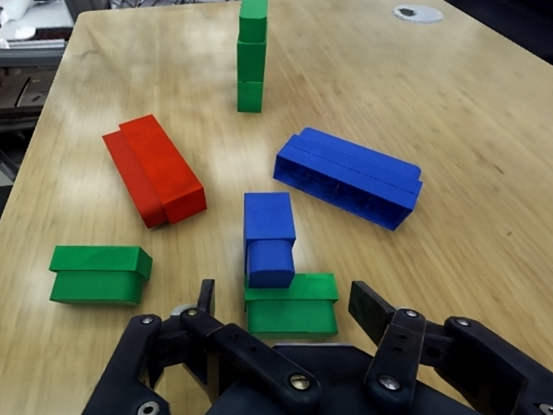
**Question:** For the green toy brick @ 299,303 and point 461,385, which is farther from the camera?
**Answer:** green toy brick @ 299,303

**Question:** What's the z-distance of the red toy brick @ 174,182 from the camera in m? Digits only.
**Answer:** 0.213

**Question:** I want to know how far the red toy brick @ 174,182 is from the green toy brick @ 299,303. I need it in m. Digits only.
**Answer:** 0.146

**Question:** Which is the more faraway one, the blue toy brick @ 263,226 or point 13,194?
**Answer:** point 13,194

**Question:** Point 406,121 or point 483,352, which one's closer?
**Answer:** point 483,352

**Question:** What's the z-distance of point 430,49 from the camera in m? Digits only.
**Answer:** 0.512

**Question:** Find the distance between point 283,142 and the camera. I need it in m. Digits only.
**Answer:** 0.316

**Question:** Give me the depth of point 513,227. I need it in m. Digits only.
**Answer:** 0.274

